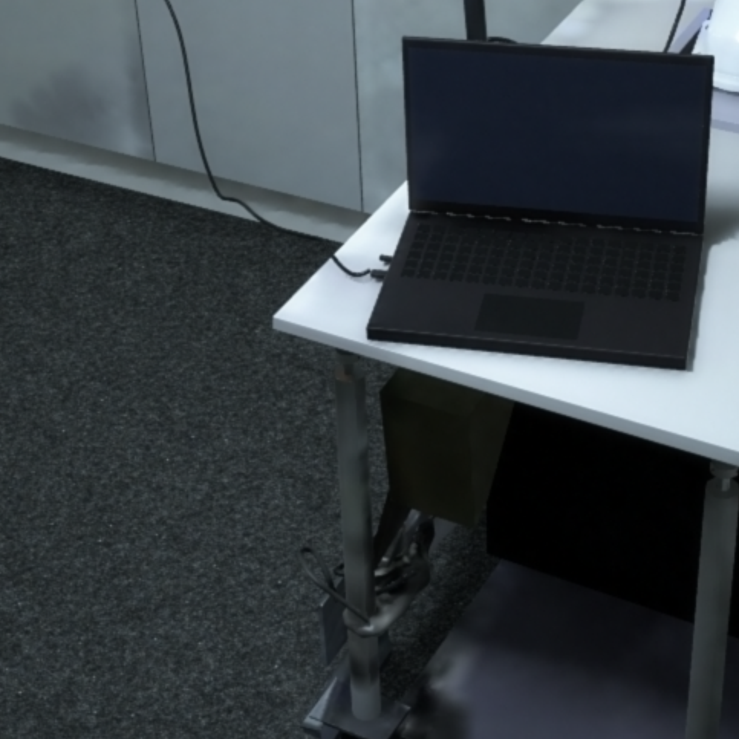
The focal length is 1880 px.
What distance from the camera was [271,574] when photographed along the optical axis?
290.3cm

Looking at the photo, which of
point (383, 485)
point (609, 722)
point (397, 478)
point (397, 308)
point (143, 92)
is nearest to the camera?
point (397, 308)

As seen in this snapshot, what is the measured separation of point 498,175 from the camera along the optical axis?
2.216 m

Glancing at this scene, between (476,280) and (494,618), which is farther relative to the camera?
(494,618)

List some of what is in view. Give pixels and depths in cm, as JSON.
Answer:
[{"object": "laptop", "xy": [439, 292], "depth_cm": 213.9}]

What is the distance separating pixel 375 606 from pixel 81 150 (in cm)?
164.8

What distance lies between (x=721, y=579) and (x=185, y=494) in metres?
1.185

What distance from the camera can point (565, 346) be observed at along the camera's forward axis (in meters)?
2.048

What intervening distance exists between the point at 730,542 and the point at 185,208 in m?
1.899

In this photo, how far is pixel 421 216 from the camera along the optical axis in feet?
7.447

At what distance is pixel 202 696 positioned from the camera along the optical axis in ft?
8.899

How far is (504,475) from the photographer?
2719mm

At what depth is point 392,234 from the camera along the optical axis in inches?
89.62

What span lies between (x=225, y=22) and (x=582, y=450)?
117.5cm

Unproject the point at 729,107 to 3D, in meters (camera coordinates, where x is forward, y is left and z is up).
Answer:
(2.454, -0.471, 0.343)

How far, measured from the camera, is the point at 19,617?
2.852 m

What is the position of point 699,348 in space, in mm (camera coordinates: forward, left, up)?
(2066, -363, 24)

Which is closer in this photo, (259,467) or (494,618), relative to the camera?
(494,618)
